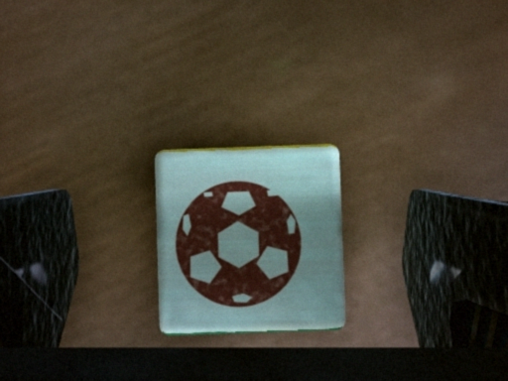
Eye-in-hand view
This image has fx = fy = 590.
- How far is the spot at pixel x=285, y=125 from the fingertips, broken down into sideways, up-down and forward-back?
- 1 cm to the right / 1 cm up / 3 cm forward
- how far sideways is the spot at pixel x=336, y=135 from the tool tip
- 2 cm to the right
- how far do I still have to push forward to be even with the spot at pixel x=336, y=135
- Around 3 cm
- how far from the spot at pixel x=400, y=236 are the gripper tips right now
- Around 4 cm
